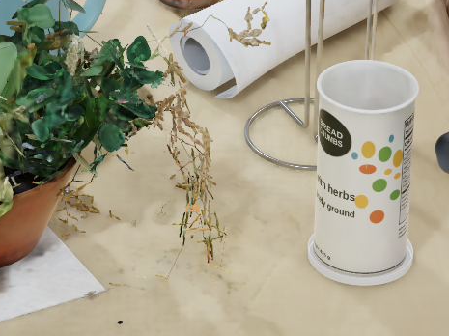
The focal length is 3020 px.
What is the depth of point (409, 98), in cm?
260.3
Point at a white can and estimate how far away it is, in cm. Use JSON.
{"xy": [379, 184], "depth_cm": 262.3}
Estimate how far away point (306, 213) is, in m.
2.77
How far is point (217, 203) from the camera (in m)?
2.78
